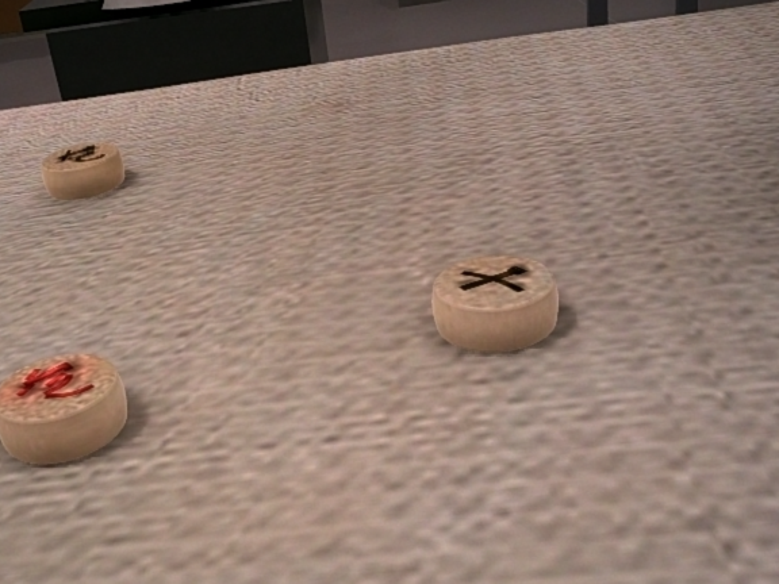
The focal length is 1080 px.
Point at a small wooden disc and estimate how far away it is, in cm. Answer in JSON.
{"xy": [524, 302], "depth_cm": 21.0}
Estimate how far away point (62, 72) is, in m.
0.590
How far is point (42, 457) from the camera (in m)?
0.200
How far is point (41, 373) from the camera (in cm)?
21.2
